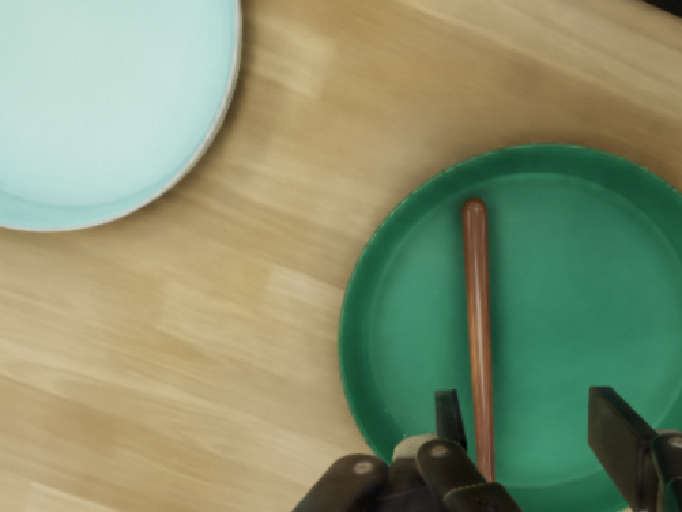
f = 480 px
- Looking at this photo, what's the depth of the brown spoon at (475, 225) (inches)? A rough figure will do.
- The brown spoon at (475, 225) sits about 8in away.
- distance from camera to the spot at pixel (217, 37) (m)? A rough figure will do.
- The depth is 0.24m.
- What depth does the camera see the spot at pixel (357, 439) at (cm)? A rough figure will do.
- 25cm, roughly.
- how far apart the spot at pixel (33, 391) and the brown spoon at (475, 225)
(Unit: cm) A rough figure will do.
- Roughly 24cm.
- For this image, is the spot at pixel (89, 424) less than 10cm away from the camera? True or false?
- False.
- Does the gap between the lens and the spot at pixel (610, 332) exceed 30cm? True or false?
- False.
